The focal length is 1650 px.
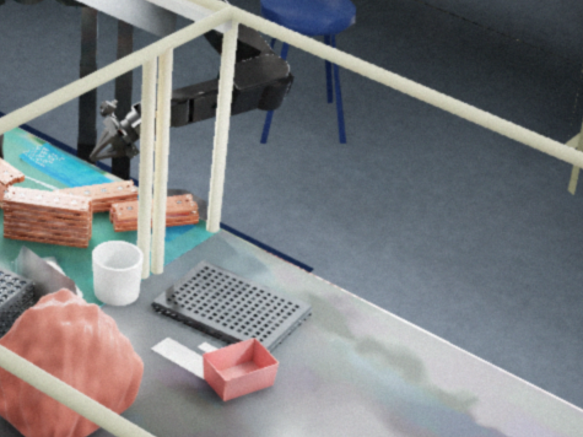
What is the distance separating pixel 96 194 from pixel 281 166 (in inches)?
69.39

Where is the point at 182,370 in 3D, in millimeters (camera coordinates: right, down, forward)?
(-227, 315, 3424)

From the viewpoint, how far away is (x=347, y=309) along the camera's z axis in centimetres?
365.1

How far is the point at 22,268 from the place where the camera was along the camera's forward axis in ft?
11.502

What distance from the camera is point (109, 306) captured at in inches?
141.18

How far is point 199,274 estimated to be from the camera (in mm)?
3676

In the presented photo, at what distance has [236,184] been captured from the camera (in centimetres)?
545.2

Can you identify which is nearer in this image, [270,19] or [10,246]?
[10,246]

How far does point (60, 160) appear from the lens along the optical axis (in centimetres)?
406.5

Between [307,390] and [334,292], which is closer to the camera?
[307,390]

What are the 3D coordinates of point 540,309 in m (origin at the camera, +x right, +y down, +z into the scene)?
(0.757, 0.278, 5.008)

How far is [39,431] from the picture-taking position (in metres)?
3.131

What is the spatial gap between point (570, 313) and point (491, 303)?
23.9 centimetres

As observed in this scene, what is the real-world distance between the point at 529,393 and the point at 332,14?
2337 millimetres

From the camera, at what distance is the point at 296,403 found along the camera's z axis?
3.366 m

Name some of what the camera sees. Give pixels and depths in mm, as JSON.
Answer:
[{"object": "small red bin", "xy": [242, 360], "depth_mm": 3447}, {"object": "dark grey grid tray", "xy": [243, 303], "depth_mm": 3598}, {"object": "blue patterned sheet", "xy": [39, 155], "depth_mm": 4072}]

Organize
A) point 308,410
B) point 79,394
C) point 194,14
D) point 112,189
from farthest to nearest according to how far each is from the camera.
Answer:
1. point 112,189
2. point 194,14
3. point 308,410
4. point 79,394

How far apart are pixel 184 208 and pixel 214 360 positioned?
56.1cm
